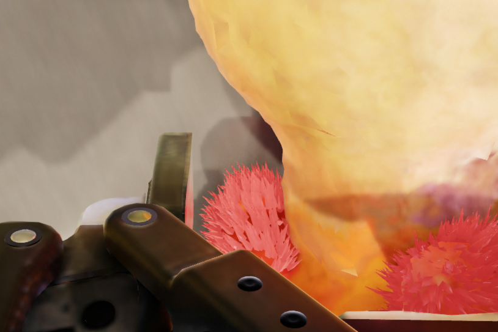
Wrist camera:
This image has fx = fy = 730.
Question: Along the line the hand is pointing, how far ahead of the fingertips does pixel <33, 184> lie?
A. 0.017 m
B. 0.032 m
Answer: B

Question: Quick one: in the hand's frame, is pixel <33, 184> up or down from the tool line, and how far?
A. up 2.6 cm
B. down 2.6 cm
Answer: B

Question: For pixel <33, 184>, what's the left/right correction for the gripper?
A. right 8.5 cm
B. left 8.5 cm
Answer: B

